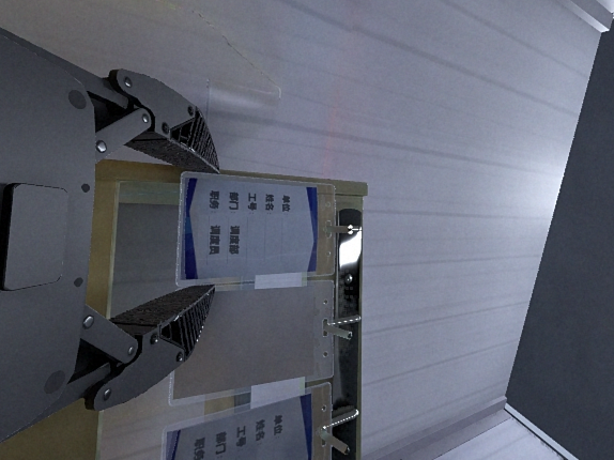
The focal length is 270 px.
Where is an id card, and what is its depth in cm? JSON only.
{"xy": [267, 334], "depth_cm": 20.1}
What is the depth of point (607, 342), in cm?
128.4
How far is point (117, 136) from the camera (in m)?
0.096
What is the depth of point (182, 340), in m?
0.135
